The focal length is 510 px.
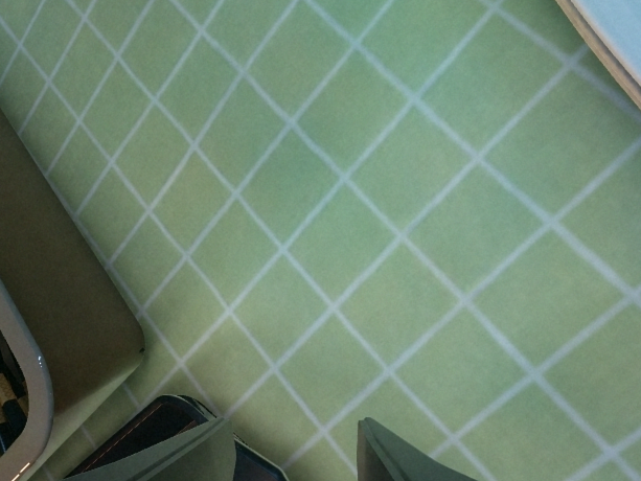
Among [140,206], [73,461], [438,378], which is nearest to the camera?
[438,378]

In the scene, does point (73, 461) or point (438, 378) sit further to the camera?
point (73, 461)

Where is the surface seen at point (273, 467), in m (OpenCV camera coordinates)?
(-0.021, 0.103, 0.231)

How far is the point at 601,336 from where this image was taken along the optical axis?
0.198 metres

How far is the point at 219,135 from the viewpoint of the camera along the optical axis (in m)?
0.274

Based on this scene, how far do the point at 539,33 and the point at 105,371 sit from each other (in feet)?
0.828

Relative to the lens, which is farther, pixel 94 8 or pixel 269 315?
pixel 94 8

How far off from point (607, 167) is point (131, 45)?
0.259 metres

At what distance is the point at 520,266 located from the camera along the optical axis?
0.691 ft

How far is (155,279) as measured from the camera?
297 millimetres

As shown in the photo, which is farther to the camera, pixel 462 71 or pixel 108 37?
pixel 108 37

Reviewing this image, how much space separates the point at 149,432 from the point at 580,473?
0.712 ft

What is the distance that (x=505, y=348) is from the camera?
0.214 metres

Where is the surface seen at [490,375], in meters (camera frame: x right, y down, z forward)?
(0.073, 0.058, 0.217)

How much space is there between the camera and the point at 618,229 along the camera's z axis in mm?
195

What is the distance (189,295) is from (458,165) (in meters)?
0.162

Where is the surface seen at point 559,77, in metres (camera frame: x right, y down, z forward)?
(0.095, -0.065, 0.202)

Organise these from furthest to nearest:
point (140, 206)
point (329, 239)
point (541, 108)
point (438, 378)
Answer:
point (140, 206) > point (329, 239) > point (438, 378) > point (541, 108)

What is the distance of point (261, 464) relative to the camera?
23.2 cm

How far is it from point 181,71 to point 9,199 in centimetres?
11.7

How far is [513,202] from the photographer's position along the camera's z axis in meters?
0.211

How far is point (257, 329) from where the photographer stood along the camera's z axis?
0.267 metres

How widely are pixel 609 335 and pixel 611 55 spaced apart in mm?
105
